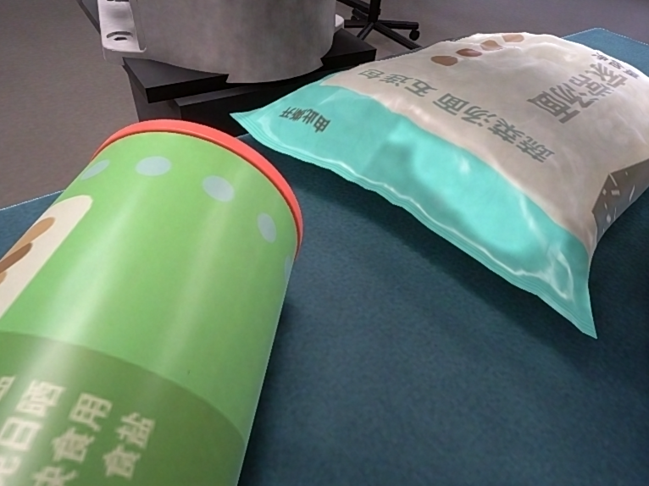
Q: Estimate the distance between the camera and the point at 62,295. Give it in cm.
A: Roughly 7.2 centimetres from the viewpoint.
Q: What's the camera's distance to the point at 152,284, in cm?
A: Maybe 7.9 centimetres.
Q: Is the distance from the camera to the point at 608,295 smaller than the distance from the camera to the point at 259,359? Yes or no?
A: no
Q: Of the point at 518,152 and the point at 135,131, which sits deeper in the scene?
A: Probably the point at 518,152.
Q: How much distance separates the camera from the point at 171,451, in cm?
A: Looks like 6.7 centimetres.
Q: How distant is the point at 171,451 from the point at 518,152, in cm?
A: It's about 15.9 centimetres.
